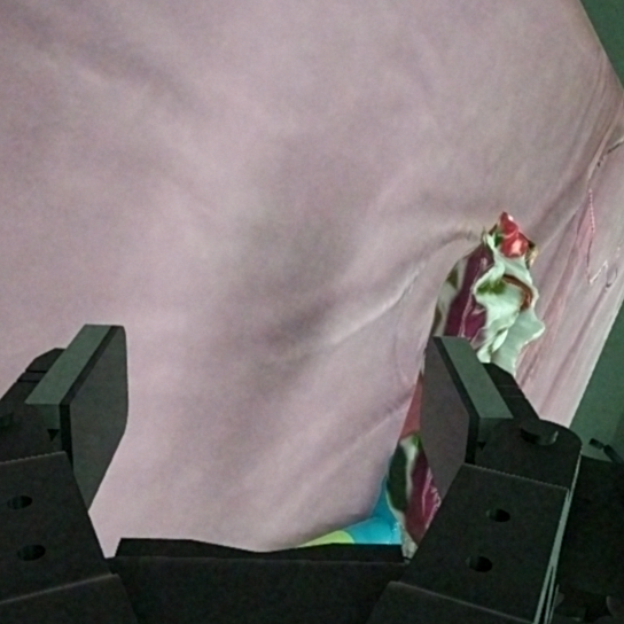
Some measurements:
Input: What depth would a depth sensor at the camera report for the point at (608,529)?
Output: 10.6 centimetres.
Input: Tell me: the point at (336,132) or the point at (404,218), which is nearer the camera?
Output: The point at (336,132).
Input: Estimate how far the point at (255,580) lies from the point at (336,132) in the physical scene.
Output: 27.3 centimetres.
Input: Say the depth of the point at (439,310).
Output: 21.5 centimetres.
